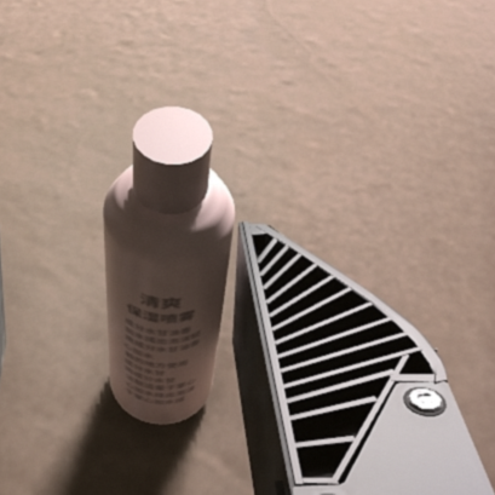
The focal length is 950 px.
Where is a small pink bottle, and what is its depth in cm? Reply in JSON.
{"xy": [166, 184], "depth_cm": 13.6}
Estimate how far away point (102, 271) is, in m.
0.21
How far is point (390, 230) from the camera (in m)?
0.22
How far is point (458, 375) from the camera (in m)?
0.20
